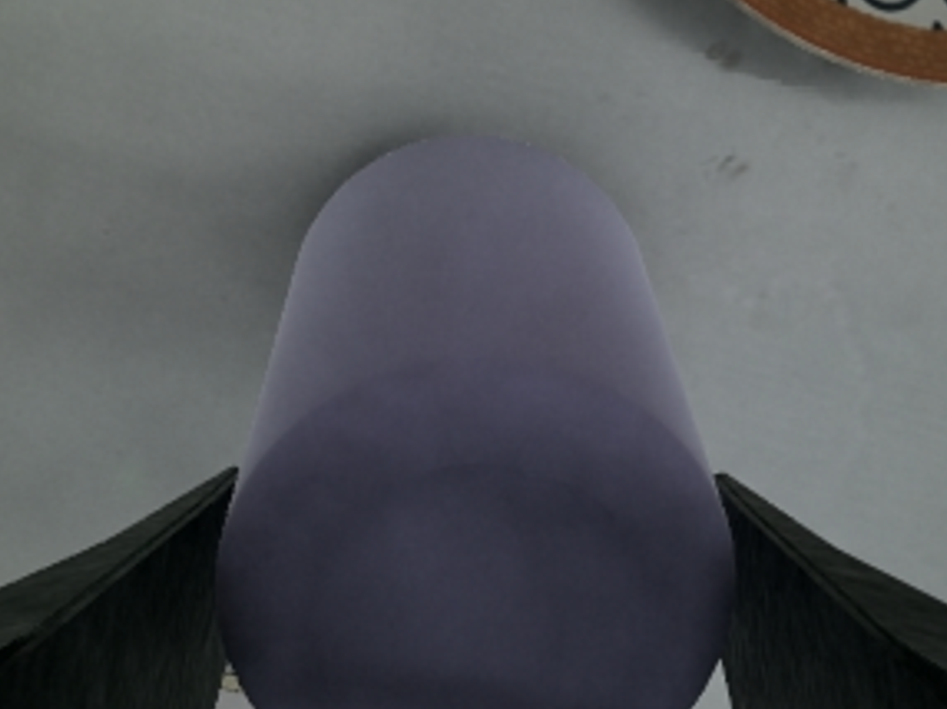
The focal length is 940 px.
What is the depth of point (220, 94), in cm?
22.4
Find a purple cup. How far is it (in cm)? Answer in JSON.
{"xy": [554, 518], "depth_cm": 10.5}
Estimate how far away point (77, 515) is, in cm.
26.3
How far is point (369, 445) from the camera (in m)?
0.100
